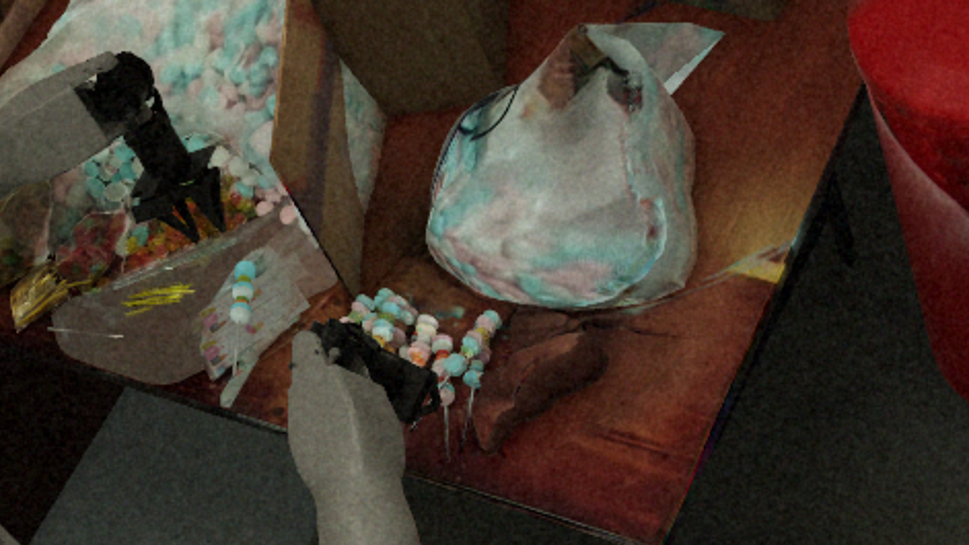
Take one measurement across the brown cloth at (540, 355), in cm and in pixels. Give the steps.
Physical span ≈ 16.4 cm
Endpoints: (473, 404), (584, 325)
Span in the image = √((584 − 473)² + (404 − 325)²) = 136 px
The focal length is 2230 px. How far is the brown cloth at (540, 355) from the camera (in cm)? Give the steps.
Distance from the camera = focal length × physical span ÷ span in the image = 2230 × 16.4 ÷ 136 = 268.9 cm
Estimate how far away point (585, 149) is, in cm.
267.1
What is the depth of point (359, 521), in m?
2.283
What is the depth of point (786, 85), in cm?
283.9
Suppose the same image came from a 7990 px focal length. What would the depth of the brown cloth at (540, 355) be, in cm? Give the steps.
Distance from the camera = focal length × physical span ÷ span in the image = 7990 × 16.4 ÷ 136 = 963.5 cm
